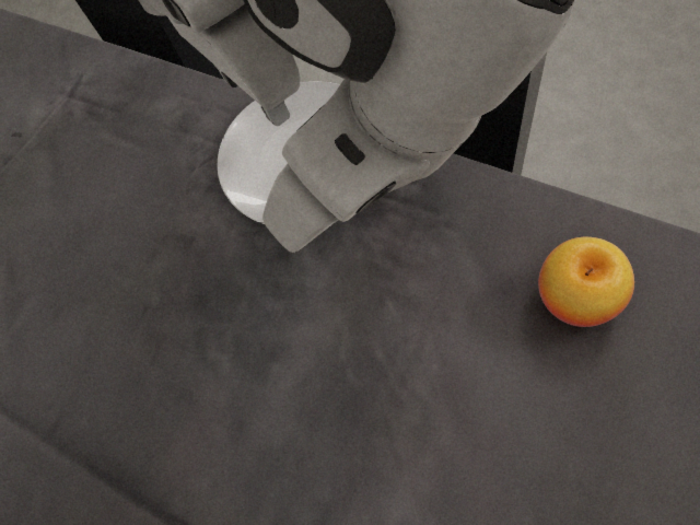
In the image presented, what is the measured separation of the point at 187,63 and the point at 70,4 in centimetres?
140.8

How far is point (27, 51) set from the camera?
2.361 feet

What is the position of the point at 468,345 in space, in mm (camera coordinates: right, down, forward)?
(99, 69, 483)

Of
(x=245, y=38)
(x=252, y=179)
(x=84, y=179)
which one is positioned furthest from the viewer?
(x=84, y=179)

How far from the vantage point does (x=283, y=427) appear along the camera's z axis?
0.48m

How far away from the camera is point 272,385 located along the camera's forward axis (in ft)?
1.62

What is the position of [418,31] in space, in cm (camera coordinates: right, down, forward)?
(3.3, -11.3, 28.4)

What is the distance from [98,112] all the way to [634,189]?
1.19m

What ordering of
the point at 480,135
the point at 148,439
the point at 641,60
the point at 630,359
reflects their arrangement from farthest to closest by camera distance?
1. the point at 641,60
2. the point at 480,135
3. the point at 148,439
4. the point at 630,359

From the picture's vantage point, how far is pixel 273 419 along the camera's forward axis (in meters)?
0.48

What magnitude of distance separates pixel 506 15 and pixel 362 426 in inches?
12.82

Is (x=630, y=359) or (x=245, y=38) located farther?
(x=630, y=359)

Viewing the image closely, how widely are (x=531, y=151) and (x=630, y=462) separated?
3.713 ft

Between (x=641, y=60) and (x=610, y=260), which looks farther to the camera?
(x=641, y=60)

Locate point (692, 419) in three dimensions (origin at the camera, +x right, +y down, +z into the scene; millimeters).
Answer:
(257, 118, 434)

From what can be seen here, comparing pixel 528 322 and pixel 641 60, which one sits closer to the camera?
pixel 528 322

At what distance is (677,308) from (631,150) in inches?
42.22

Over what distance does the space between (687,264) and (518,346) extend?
6.24 inches

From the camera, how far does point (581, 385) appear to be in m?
0.46

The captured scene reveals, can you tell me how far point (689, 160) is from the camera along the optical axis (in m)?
1.37

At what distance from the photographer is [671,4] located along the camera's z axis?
1578mm

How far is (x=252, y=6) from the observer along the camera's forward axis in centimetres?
31.7

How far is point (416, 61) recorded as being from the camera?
0.30 metres
